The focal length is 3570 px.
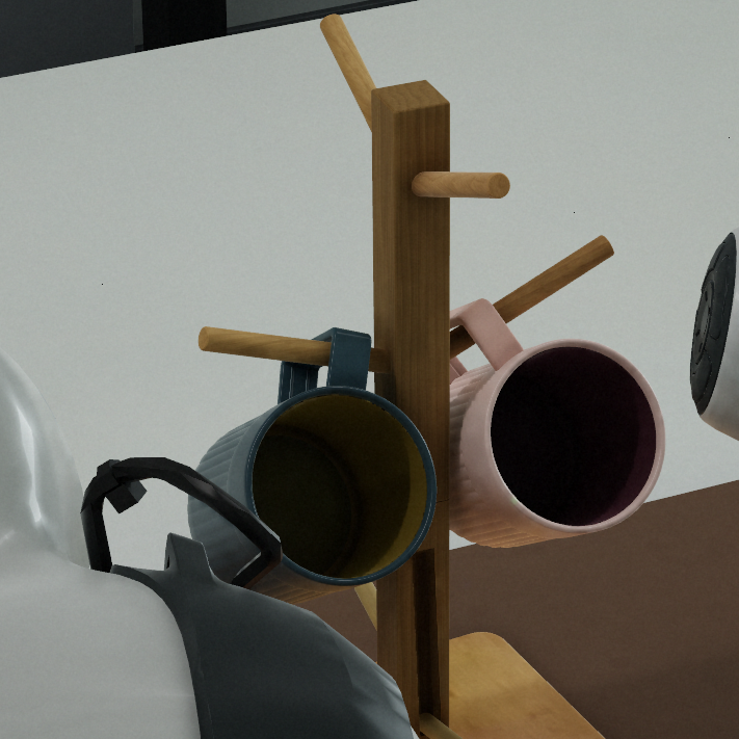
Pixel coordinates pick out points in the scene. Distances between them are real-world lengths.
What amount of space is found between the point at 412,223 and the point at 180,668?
0.822 m

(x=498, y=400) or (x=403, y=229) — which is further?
(x=498, y=400)

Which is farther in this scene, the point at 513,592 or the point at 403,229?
the point at 513,592

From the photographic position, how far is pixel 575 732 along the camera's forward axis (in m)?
1.591

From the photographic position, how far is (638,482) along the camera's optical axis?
1487 mm

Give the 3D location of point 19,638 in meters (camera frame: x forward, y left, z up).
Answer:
(0.624, 0.061, -0.047)

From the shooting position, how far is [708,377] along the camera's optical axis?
130.3cm

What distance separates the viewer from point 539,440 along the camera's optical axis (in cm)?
155.9

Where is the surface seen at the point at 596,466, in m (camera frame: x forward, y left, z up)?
(1.543, -0.098, -0.042)

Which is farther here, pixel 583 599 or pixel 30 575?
pixel 583 599

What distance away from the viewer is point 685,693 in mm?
1637

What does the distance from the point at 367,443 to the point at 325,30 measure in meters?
0.173

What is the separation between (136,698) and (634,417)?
0.903 metres

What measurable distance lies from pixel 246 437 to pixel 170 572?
2.570 ft

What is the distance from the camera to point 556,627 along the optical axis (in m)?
1.685

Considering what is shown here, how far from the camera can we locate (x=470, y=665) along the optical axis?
163.8 centimetres

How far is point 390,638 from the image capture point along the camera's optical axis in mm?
1536
